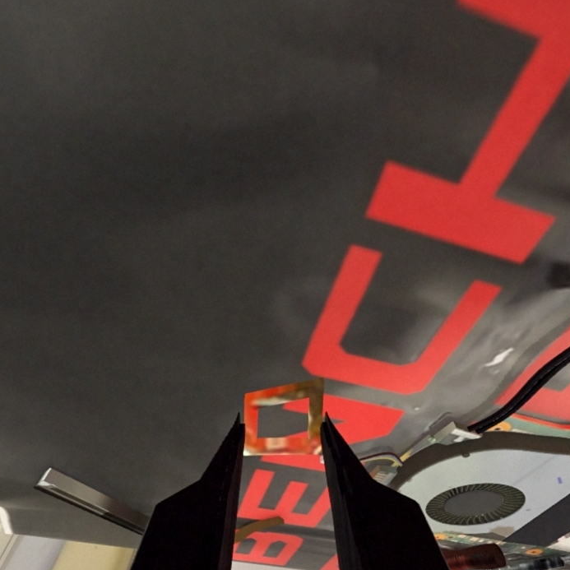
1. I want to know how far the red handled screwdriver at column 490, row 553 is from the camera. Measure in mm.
187
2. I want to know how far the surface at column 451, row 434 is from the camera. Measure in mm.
131
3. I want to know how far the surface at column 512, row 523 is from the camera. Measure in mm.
161
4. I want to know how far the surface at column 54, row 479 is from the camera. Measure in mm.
160
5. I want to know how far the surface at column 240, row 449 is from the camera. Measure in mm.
75
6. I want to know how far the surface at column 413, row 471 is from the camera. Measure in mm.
139
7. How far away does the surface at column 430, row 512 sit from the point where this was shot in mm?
159
